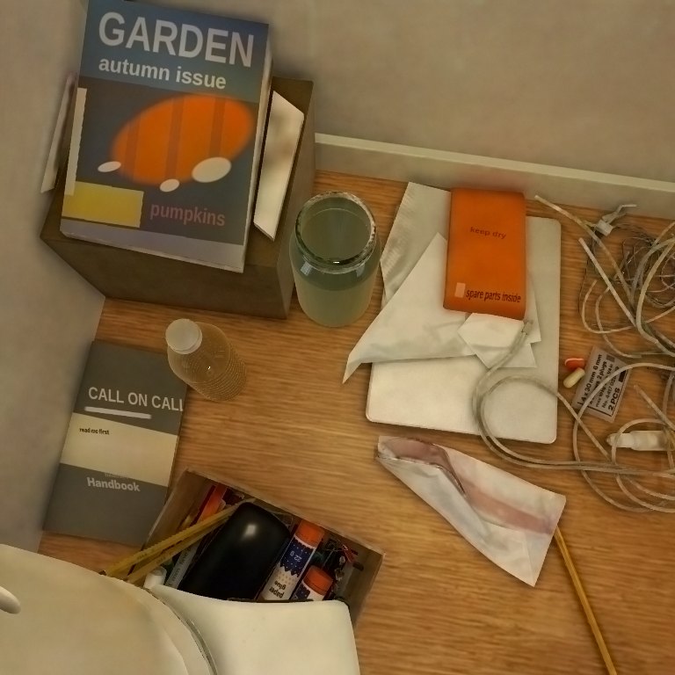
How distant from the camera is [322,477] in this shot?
586 millimetres

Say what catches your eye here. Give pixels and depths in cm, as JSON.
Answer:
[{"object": "crumpled white paper", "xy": [468, 497], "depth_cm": 58.2}, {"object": "orange booklet", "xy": [475, 275], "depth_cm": 62.1}, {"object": "long yellow pencil", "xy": [185, 534], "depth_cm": 48.0}, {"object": "green glass jar", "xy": [324, 268], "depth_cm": 47.9}, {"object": "tangled cables", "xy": [652, 408], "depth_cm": 57.6}, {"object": "grey booklet", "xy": [121, 453], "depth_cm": 57.9}]

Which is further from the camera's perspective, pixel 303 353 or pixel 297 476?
pixel 303 353

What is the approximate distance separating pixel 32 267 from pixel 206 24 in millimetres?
279

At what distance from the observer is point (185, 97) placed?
1.586ft

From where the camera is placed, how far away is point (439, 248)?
645 mm

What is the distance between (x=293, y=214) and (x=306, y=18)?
0.585 ft

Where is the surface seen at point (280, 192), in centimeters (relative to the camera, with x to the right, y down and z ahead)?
(-5.3, -13.6, 49.3)

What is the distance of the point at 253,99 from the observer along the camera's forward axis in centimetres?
48.4

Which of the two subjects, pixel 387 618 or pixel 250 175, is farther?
pixel 387 618

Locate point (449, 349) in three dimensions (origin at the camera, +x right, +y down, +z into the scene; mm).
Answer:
(129, 14, 604)

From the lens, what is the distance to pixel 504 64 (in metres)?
0.50

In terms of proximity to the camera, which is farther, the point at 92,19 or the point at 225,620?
the point at 92,19

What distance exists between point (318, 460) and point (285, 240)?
9.76 inches

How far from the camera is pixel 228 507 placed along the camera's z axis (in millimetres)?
533

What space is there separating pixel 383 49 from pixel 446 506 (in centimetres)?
47.3

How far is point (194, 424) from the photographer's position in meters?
0.60

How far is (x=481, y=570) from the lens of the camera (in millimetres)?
564
